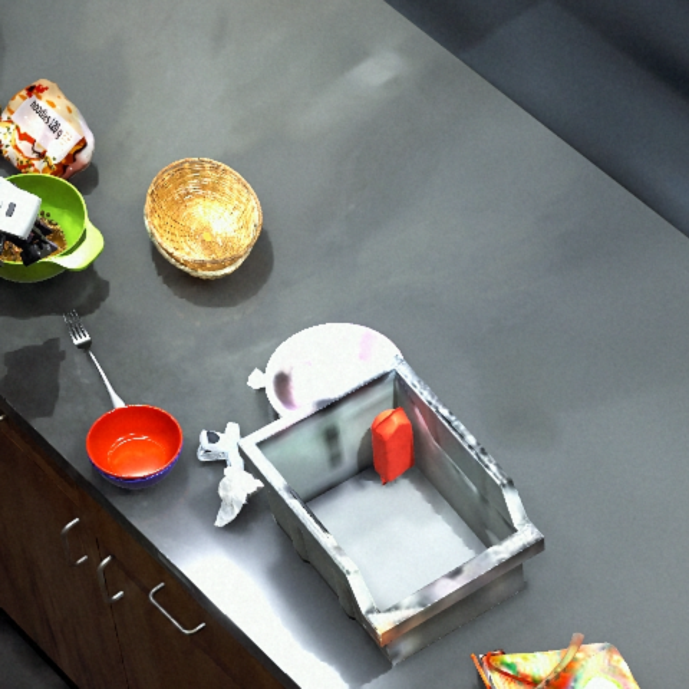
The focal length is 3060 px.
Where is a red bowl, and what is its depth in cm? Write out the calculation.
Pixel: (122, 434)
Opposite edges: (86, 442), (182, 442)
Size in pixels = 182 - 86 = 96 px
Actual size ~ 13.9 cm
Distance = focal length * actual size / size in pixels = 3060 * 13.9 / 96 = 443.1 cm
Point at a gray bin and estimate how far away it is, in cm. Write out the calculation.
Pixel: (458, 537)
Opposite edges: (329, 392), (466, 623)
Size in pixels = sqrt((466 - 329)**2 + (623 - 392)**2) = 269 px
Actual size ~ 37.9 cm
Distance = focal length * actual size / size in pixels = 3060 * 37.9 / 269 = 431.1 cm
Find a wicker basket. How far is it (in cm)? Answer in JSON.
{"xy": [210, 228], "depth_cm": 474.1}
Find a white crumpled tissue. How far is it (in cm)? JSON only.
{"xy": [230, 493], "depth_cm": 437.6}
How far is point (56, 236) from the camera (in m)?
4.734
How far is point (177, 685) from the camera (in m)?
4.725
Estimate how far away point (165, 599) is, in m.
4.476
